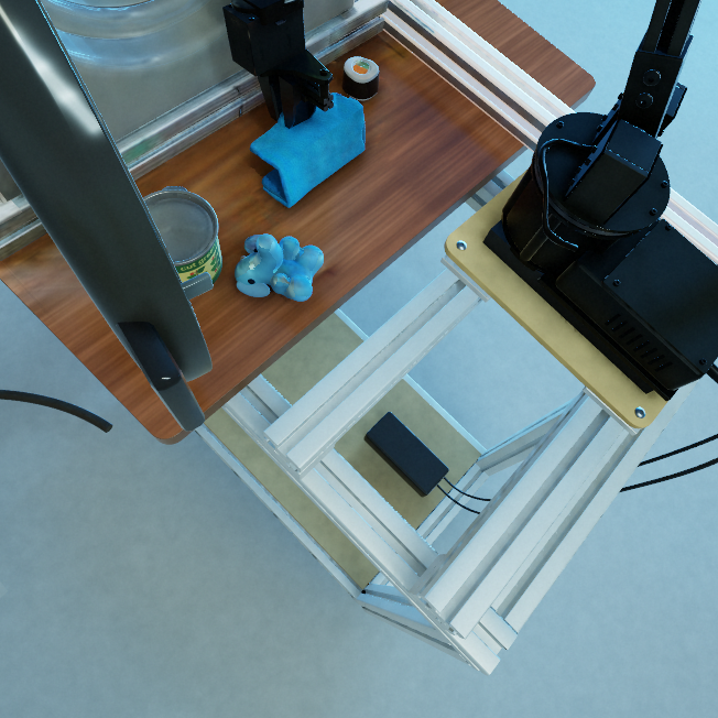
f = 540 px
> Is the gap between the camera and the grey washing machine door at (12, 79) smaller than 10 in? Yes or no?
yes
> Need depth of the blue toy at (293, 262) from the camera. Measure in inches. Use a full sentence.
From the viewpoint of this photo, the blue toy at (293, 262) is 17.4 in away.
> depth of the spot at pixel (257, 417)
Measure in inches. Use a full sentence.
The depth of the spot at pixel (257, 417) is 17.5 in.
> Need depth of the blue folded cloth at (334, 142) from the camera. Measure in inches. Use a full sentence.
The photo places the blue folded cloth at (334, 142) at a depth of 19.2 in.
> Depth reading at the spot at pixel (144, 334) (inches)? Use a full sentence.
The distance from the camera to the spot at pixel (144, 334) is 6.9 in.
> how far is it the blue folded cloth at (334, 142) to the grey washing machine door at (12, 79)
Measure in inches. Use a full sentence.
distance from the blue folded cloth at (334, 142) to the grey washing machine door at (12, 79) is roughly 15.1 in
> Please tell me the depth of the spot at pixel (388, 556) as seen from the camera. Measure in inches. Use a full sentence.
The distance from the camera to the spot at pixel (388, 556) comes out to 16.4 in.
